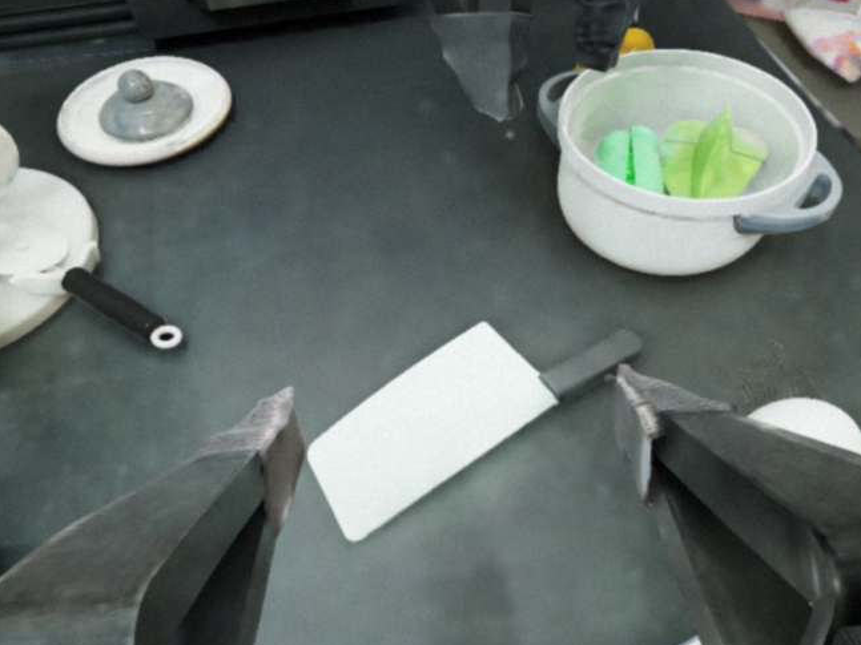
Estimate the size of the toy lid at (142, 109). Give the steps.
Real span ≈ 4.8 cm
Edge pixels: (109, 97), (181, 124)
Apparent span = √((181 − 109)² + (124 − 97)²) = 77 px
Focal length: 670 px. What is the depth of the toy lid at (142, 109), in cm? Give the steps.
Depth = focal length × real span / apparent span = 670 × 4.8 / 77 = 41.8 cm
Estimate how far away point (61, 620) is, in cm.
7.4
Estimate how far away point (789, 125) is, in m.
0.321
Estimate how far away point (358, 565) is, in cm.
25.6
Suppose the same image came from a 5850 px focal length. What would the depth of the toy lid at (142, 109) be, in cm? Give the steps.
Depth = focal length × real span / apparent span = 5850 × 4.8 / 77 = 364.7 cm
